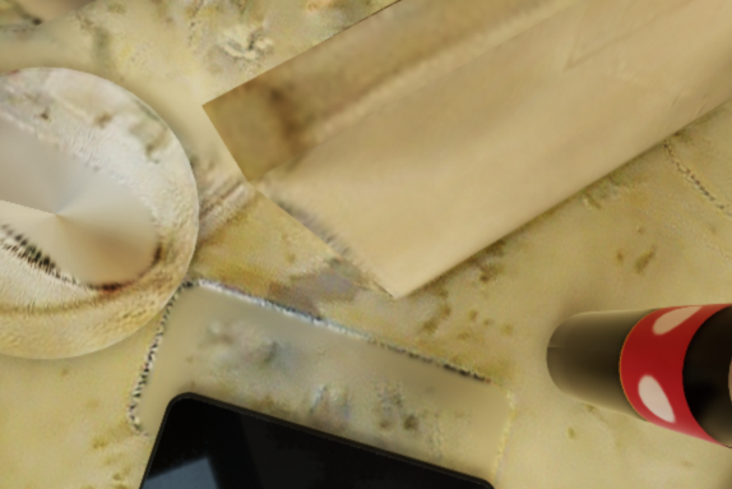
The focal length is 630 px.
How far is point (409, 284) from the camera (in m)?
0.323
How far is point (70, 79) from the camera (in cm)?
31.6
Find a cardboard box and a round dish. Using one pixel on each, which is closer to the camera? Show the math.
Cardboard box: pixel (458, 116), depth ~ 18.8 cm
Round dish: pixel (40, 248), depth ~ 31.6 cm
Depths: 18.8 < 31.6
Closer to the camera: cardboard box
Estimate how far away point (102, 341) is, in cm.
31.1
